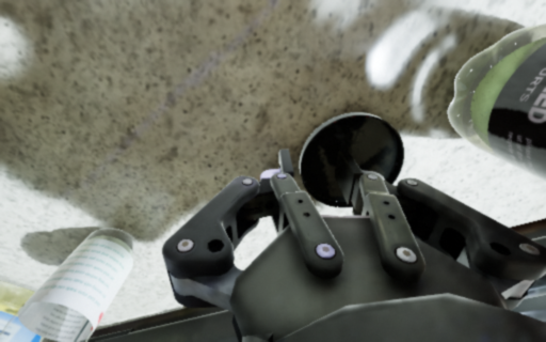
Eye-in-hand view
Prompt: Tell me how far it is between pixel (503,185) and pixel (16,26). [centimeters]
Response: 36.0cm

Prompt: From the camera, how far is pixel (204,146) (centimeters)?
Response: 17.5cm

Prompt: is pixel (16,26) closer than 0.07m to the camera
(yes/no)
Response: No

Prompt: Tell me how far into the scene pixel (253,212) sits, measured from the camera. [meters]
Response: 0.123m

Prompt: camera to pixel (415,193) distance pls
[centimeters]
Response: 11.5cm

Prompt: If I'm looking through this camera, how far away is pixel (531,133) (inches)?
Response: 4.1in

